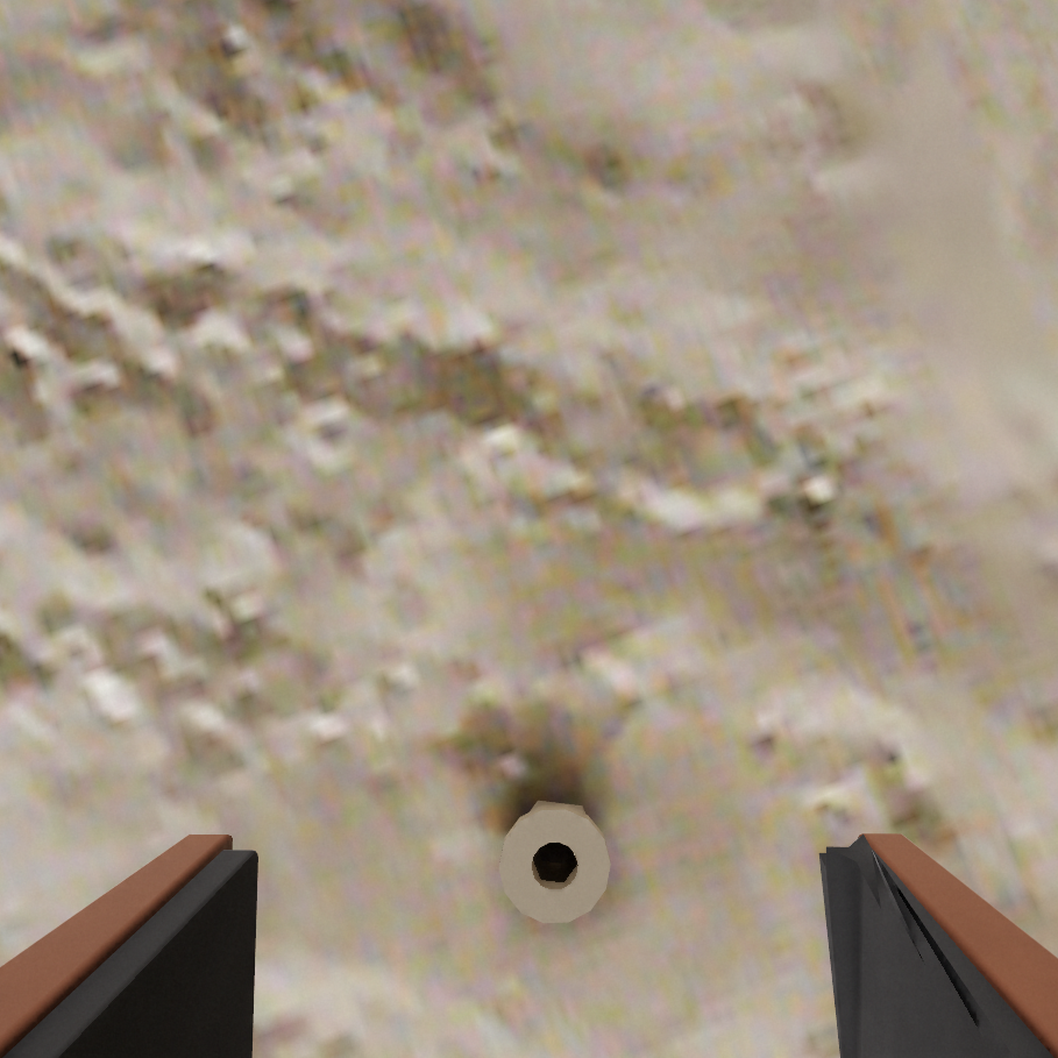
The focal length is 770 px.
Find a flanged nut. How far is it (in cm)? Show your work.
Position in the image: (574, 879)
Endpoints: (548, 922), (562, 803)
Size in pixels = √((562 − 548)² + (922 − 803)²) = 120 px
True size ≈ 1.5 cm
Distance = focal length × true size / size in pixels = 770 × 1.5 / 120 = 9.6 cm
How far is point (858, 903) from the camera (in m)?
0.07
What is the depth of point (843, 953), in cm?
6.8
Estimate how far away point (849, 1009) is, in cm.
6.7
